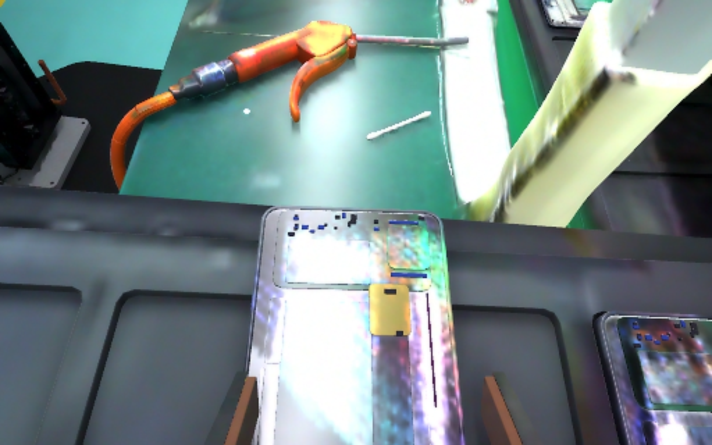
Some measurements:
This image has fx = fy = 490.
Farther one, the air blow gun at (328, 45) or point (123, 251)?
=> I'd go with the air blow gun at (328, 45).
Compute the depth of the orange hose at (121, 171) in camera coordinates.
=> 498 millimetres, roughly.
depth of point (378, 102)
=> About 497 millimetres.
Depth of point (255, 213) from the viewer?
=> Roughly 247 millimetres.
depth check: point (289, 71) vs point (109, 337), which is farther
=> Point (289, 71) is further.
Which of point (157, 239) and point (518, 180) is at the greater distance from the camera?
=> Point (518, 180) is further away.
